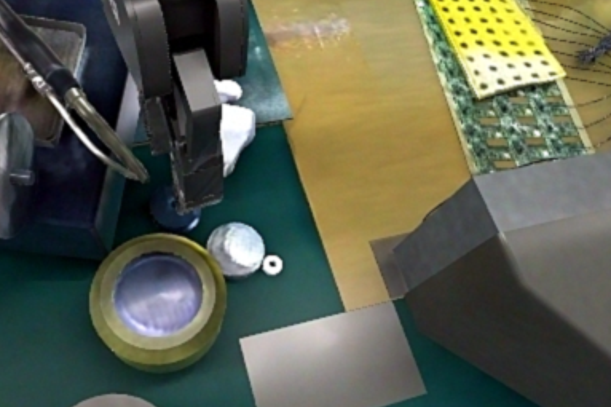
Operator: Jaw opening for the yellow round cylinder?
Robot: 8.9 centimetres
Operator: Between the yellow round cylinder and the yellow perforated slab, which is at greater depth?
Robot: The yellow perforated slab
